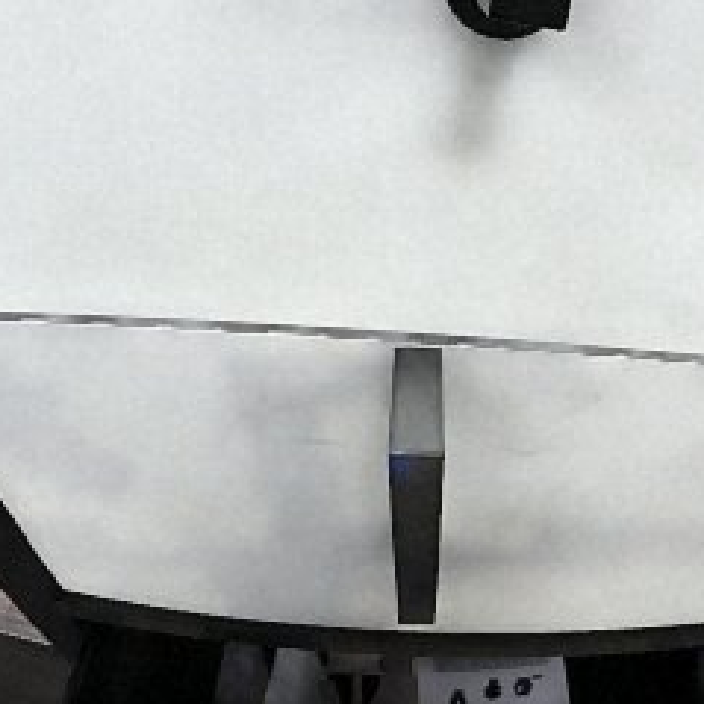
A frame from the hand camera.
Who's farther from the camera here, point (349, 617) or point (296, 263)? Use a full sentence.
Of the two, point (349, 617) and point (296, 263), the farther is point (349, 617).
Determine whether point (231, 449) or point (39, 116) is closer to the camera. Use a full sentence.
Of point (231, 449) and point (39, 116), the camera is closer to point (39, 116).
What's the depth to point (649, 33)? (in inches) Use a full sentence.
From the look of it, point (649, 33) is 3.6in from the camera.
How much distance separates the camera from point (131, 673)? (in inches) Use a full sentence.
Seen from the camera, point (131, 673) lies at a depth of 12.1in.
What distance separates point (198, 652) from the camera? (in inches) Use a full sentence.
Point (198, 652) is at a depth of 17.5in.
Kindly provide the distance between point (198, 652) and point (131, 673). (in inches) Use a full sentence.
A straight line from point (198, 652) to point (131, 673) would be 5.9in long.
